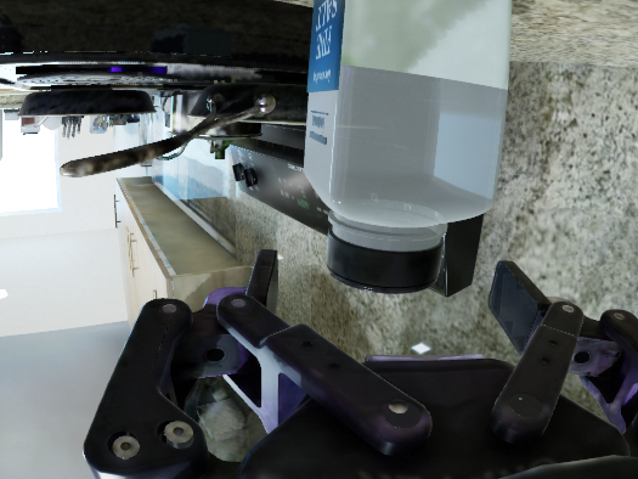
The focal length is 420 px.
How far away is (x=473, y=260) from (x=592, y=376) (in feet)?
1.61

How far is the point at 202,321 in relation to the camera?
0.11 meters

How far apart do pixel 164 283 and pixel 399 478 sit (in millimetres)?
1206

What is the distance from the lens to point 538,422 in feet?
0.22

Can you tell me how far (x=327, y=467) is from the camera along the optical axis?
66 mm

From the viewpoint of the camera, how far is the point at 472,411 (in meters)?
0.08

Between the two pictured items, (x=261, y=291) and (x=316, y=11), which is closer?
(x=261, y=291)

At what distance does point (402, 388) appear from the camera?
0.09m

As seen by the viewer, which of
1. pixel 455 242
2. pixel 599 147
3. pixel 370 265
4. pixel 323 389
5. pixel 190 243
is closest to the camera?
pixel 323 389

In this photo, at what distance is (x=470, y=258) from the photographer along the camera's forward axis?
22.73 inches

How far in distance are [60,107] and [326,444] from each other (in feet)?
2.47

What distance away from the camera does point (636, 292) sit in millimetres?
391

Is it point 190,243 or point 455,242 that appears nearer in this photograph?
point 455,242

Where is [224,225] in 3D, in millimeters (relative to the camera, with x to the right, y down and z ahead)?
(-348, -49, 1502)

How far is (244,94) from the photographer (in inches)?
16.51

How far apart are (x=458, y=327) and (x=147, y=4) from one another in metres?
0.61

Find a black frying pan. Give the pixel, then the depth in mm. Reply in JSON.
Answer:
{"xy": [213, 101], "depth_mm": 425}

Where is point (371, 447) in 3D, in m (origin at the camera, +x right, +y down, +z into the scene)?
(0.009, 0.039, 0.070)
